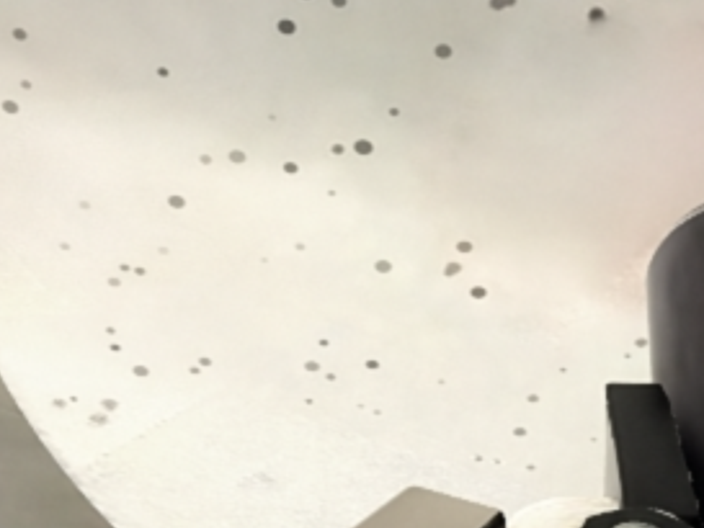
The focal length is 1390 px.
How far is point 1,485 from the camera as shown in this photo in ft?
4.112

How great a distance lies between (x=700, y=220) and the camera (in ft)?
0.560

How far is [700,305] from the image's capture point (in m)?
0.161

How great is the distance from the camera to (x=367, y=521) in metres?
0.116

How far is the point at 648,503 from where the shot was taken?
13.3 cm
